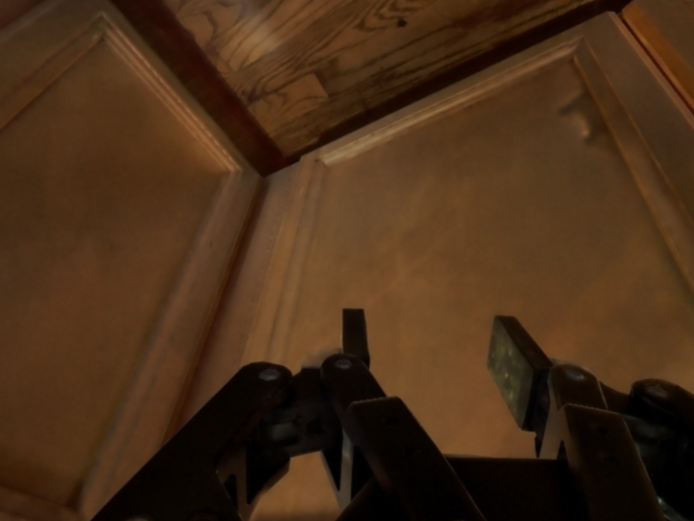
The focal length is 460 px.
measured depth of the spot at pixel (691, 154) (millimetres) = 339
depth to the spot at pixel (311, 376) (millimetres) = 122
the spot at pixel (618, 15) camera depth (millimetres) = 545
